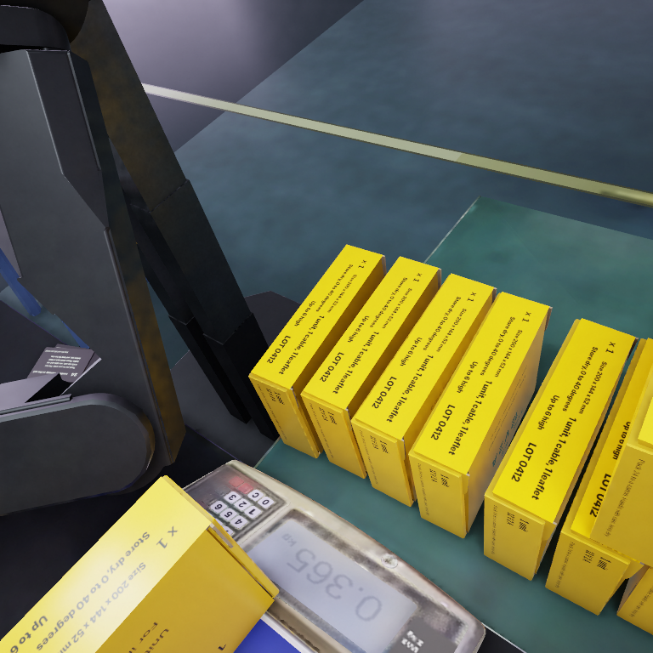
For this image, determine the depth of point <41, 266>.
=> 426 millimeters
Can you tell me which is farther away, point <293, 354> or point <47, 48>?
=> point <293, 354>
Who's farther from the camera here, point <445, 190> or point <274, 535>?
=> point <445, 190>
Please tell me the depth of point <426, 357> as seen from the camera.
=> 552 millimeters
If I'm looking through this camera, how far away is point <155, 451>?
=> 468 millimeters
